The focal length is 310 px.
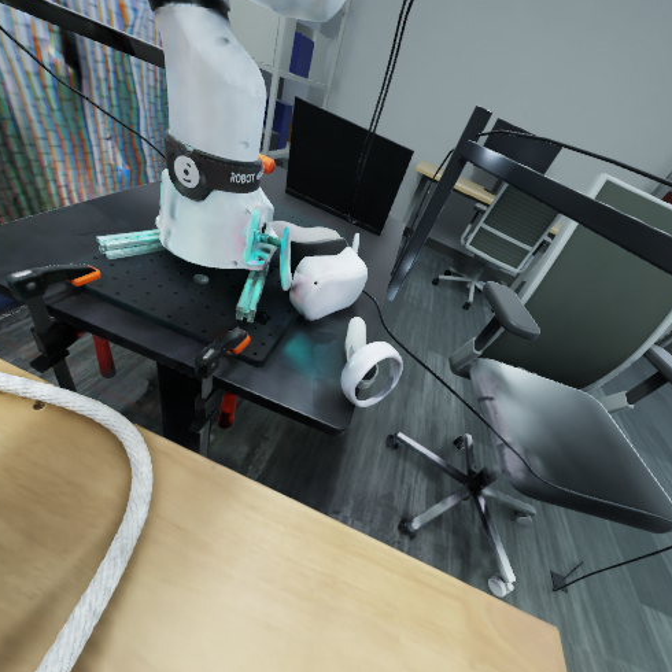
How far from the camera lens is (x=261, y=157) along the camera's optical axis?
0.51 metres

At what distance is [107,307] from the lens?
1.384ft

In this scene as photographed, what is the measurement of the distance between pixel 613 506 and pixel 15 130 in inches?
75.58

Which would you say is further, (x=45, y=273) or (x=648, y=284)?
(x=648, y=284)

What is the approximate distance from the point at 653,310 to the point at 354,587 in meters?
1.18

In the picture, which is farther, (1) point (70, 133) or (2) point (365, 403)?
(1) point (70, 133)

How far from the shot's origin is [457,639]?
0.23m

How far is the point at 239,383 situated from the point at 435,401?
146.1 cm

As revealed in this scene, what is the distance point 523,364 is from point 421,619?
103.8 cm

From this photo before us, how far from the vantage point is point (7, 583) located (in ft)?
0.60

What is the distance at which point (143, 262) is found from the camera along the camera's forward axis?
0.51 m

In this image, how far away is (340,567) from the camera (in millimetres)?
251

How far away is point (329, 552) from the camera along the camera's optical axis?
259mm

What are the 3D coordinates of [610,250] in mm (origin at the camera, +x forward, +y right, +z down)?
(902, 747, -198)

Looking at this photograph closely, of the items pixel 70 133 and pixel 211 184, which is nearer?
pixel 211 184

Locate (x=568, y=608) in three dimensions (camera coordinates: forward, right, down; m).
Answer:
(0.959, 0.834, 1.007)

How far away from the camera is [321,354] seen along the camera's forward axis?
1.614 ft
